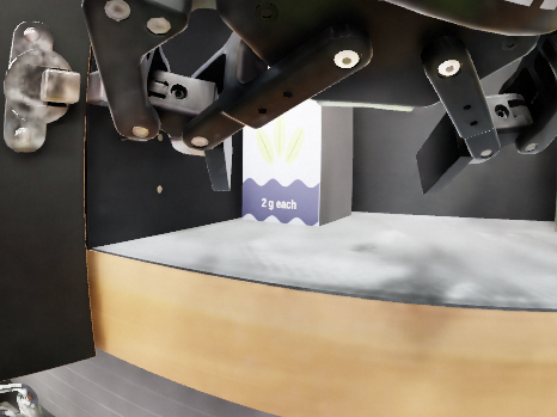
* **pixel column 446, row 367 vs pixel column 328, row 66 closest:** Pixel column 328, row 66.
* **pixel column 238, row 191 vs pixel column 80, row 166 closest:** Pixel column 80, row 166.
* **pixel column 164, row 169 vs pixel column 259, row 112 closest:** Pixel column 259, row 112.
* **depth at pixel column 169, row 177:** 229 millimetres.
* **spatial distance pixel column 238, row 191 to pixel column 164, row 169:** 97 millimetres.
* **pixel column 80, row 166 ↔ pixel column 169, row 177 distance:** 76 millimetres.
